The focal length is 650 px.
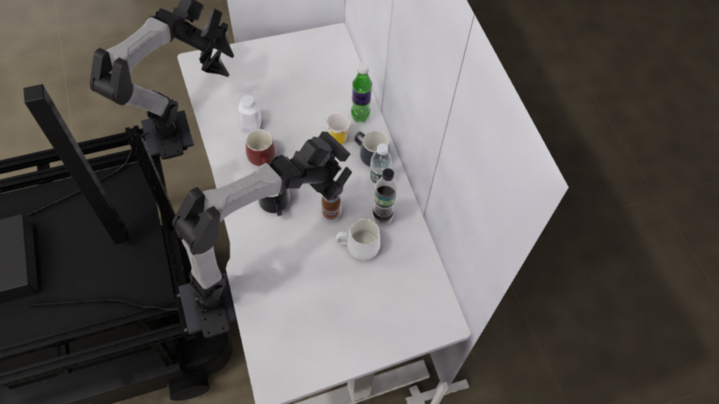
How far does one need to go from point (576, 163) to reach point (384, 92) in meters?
1.312

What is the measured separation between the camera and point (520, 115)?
116.4 cm

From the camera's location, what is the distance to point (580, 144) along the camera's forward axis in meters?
3.025

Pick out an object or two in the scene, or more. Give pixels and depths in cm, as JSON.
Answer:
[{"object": "red cup", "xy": [256, 147], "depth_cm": 203.7}, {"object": "white bottle", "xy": [246, 108], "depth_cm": 198.1}, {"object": "cola bottle", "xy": [389, 192], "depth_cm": 176.3}, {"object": "green soda bottle", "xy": [363, 90], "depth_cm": 195.7}, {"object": "white mug", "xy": [367, 247], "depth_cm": 180.0}]

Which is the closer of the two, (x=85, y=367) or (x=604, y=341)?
(x=85, y=367)

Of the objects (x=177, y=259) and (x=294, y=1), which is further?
(x=294, y=1)

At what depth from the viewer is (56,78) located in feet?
10.205

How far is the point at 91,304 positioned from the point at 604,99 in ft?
8.121

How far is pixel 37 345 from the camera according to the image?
5.716ft

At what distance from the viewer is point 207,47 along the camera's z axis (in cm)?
191.4

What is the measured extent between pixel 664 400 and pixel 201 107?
1.980m

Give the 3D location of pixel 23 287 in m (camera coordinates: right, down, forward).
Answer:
(-0.916, 0.233, 1.784)

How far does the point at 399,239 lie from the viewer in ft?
6.232

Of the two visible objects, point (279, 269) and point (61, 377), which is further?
point (61, 377)

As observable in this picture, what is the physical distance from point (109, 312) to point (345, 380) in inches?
27.12

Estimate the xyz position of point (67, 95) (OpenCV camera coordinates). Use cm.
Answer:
(-136.8, -50.1, 306.2)

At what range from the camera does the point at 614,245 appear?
9.071 ft

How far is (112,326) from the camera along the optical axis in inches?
69.94
